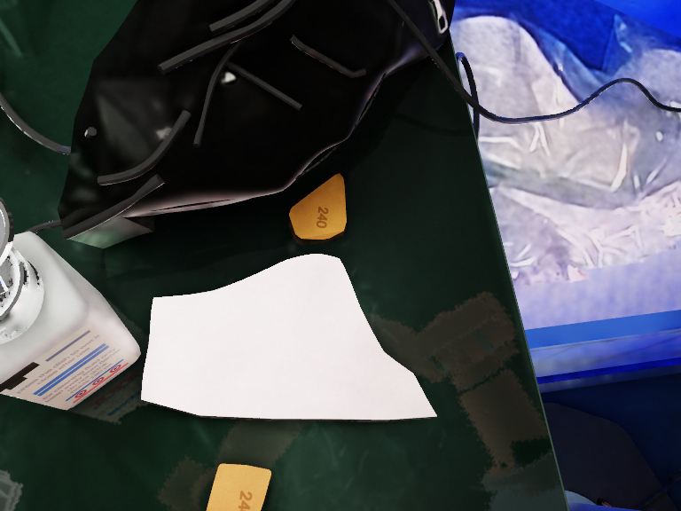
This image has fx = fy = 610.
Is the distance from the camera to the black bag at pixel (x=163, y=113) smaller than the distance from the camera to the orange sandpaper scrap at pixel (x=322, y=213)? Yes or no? Yes
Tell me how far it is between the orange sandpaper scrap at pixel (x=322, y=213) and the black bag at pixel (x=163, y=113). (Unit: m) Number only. 0.117
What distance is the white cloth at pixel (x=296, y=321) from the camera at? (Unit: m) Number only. 0.361
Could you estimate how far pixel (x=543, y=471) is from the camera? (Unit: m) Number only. 0.353
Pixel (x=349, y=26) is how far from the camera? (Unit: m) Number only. 0.356
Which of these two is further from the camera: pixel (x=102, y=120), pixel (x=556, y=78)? pixel (x=556, y=78)
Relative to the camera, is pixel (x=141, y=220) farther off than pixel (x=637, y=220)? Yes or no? No
